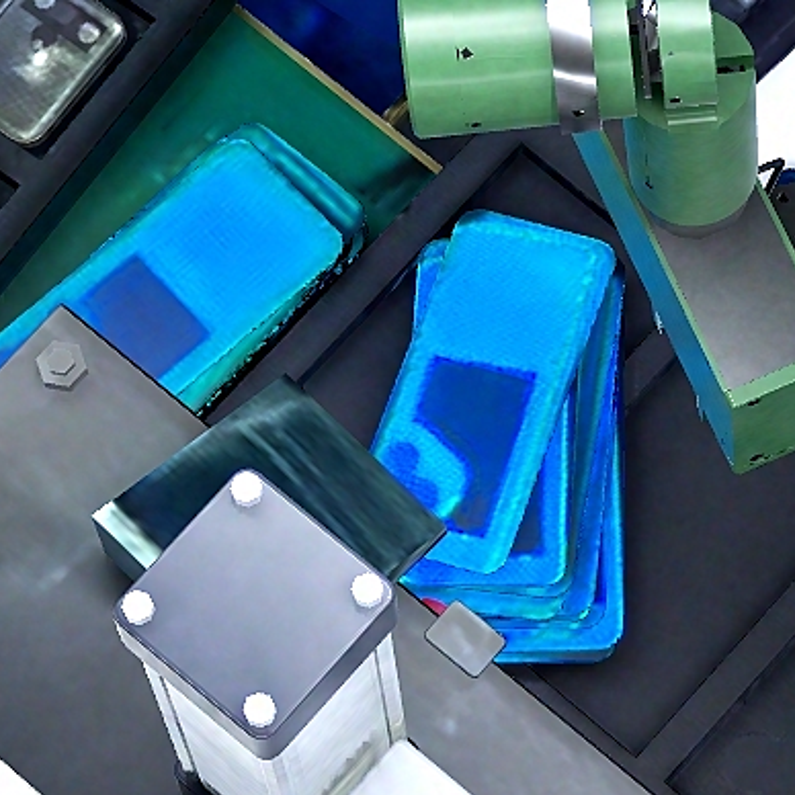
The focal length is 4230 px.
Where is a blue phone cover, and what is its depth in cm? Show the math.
Pixel: (488, 355)
Edge pixels: (403, 360), (559, 417)
Size in the image = sqrt((559 - 403)^2 + (417 - 360)^2) = 166 px
Physical size ≈ 7.3 cm
Distance from the camera = focal length * physical size / size in the image = 4230 * 7.3 / 166 = 186.0 cm
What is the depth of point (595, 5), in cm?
128.3
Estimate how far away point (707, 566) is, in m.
1.797
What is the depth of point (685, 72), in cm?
128.9
